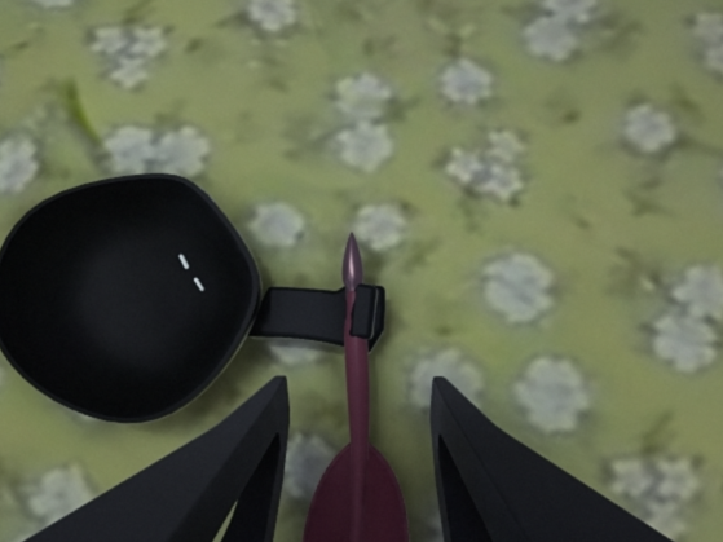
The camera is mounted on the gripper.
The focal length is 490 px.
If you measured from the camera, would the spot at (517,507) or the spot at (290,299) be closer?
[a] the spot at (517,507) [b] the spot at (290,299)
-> [a]
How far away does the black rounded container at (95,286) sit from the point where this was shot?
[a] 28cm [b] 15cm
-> [b]
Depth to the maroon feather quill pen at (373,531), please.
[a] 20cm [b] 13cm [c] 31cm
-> [b]
